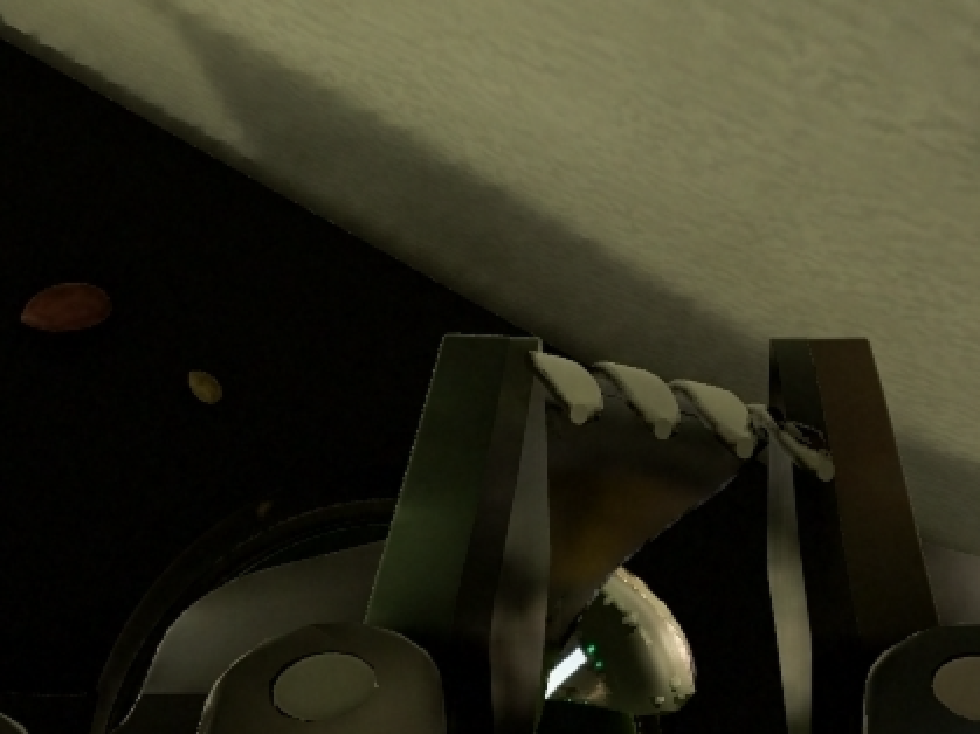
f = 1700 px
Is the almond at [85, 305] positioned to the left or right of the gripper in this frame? left
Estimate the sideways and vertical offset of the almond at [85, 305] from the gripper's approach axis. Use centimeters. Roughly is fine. left by 13, down by 10
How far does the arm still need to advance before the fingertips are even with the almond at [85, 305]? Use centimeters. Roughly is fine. 22
